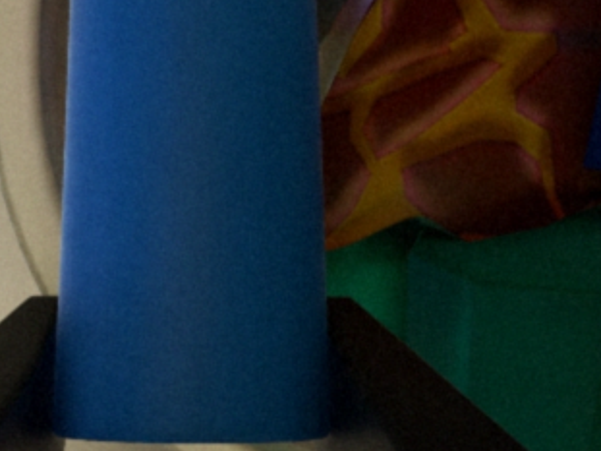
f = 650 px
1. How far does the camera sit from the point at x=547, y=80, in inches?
4.2 inches
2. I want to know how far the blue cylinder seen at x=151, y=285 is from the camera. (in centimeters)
5.7 centimeters
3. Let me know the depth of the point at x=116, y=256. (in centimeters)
5.9 centimeters
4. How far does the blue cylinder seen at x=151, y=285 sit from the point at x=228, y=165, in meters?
0.013 meters
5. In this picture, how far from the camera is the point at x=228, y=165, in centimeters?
6.1 centimeters
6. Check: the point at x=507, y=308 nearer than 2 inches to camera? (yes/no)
No
